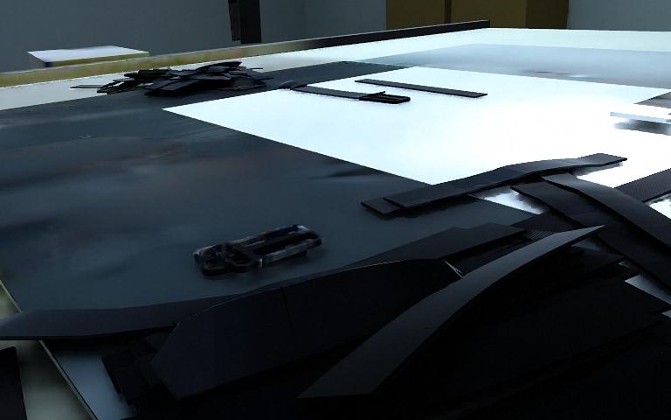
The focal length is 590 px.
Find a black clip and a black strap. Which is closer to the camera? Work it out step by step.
Black clip: pixel (245, 253), depth ≈ 19.4 cm
Black strap: pixel (261, 337), depth ≈ 12.0 cm
Depths: 12.0 < 19.4
Answer: black strap
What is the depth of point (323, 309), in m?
0.129
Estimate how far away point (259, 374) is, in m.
0.123
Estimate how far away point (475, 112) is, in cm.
41.4
